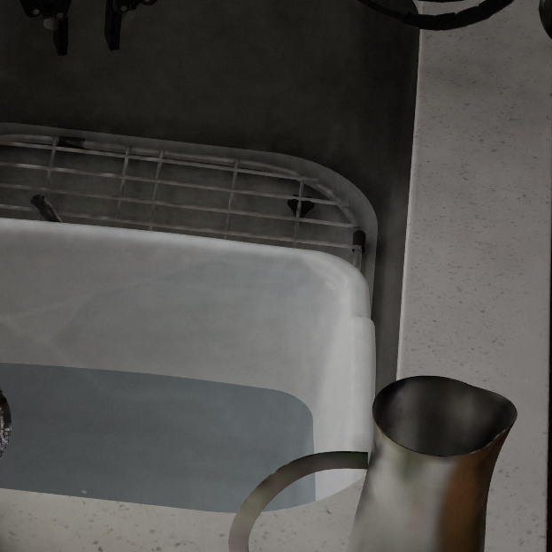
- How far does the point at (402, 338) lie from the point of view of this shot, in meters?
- around 2.35 m
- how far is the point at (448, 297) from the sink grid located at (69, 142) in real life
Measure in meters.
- around 0.57 m
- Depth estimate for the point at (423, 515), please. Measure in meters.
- around 2.02 m
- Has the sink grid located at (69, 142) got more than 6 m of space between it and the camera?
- no
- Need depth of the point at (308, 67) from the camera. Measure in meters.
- around 2.84 m
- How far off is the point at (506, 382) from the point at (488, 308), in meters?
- around 0.08 m
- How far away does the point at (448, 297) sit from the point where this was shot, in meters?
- around 2.39 m
